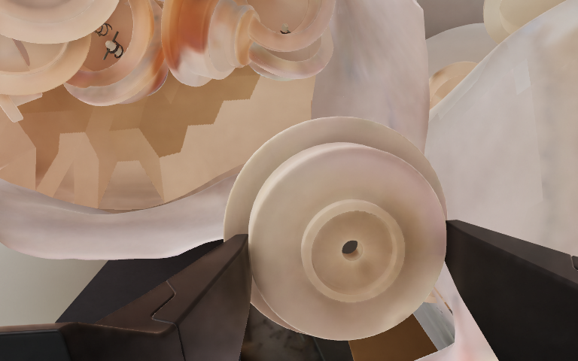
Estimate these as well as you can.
**Is the point at (299, 234) less than 0.04 meters out from the lens? Yes or no?**
no

**Depth estimate for the small disc at (275, 203), please. Report lengths in m.**
approx. 0.097 meters

**I want to know how far the point at (269, 89) is from the camera. Report lengths in m.**
approx. 0.309 meters

**Tell me the distance from the viewpoint to the point at (369, 196). Report lengths in m.**
approx. 0.099 meters

**The point at (494, 292) or the point at (437, 135), which one's closer?**
the point at (494, 292)

**Distance of the point at (417, 98) from the lens in m?**
approx. 0.207 meters

